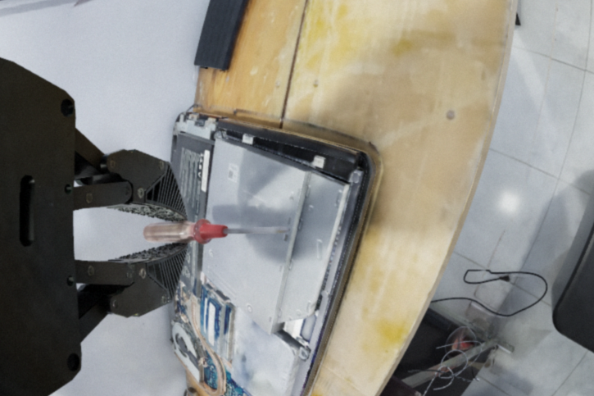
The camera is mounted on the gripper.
alignment offset from the gripper axis to the black flat slab at (216,47): right: 0.5 cm / up: 16.9 cm
left/right shift for the shiny silver hard drive at (259,365): right: 4.4 cm
in-hand camera vertical offset from the tool axis to the shiny silver hard drive at (259,365): down: 11.8 cm
